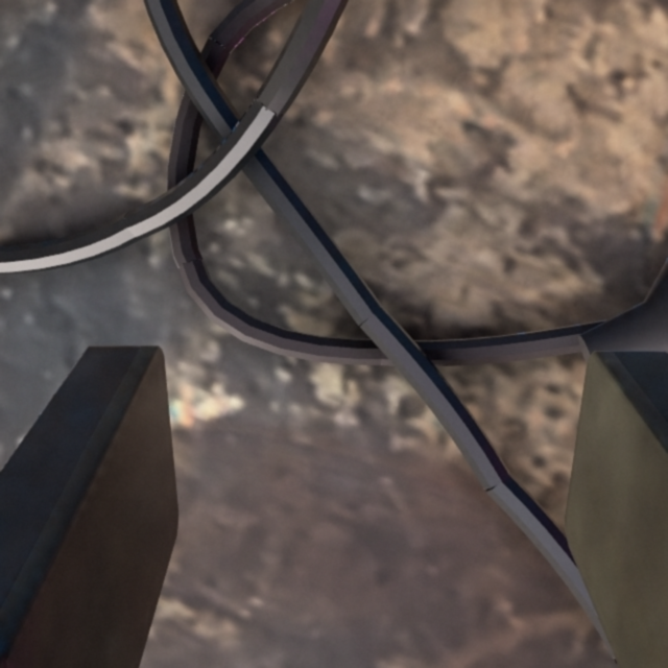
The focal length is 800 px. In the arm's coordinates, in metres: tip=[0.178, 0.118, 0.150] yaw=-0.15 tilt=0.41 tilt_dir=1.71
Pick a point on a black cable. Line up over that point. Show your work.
Black cable: pixel (143, 219)
Spot straight below the gripper: (411, 361)
Offset right in the picture ~ -0.070 m
Offset up in the picture ~ 0.037 m
Picture right, in the arm's axes = (cos(yaw), sin(yaw)) = (cos(-0.15), sin(-0.15)) = (0.989, -0.149)
Picture up, in the arm's axes = (-sin(yaw), cos(yaw)) = (0.149, 0.989)
Move = offset right * picture right + offset up * picture up = -0.070 * (0.989, -0.149) + 0.037 * (0.149, 0.989) = (-0.064, 0.047) m
New position = tip + move = (0.178, 0.118) + (-0.064, 0.047) = (0.114, 0.165) m
Distance to move = sqrt((-0.064)**2 + 0.047**2) = 0.079 m
Lined up before the move (within 0.02 m)? 0.079 >= 0.02, so no
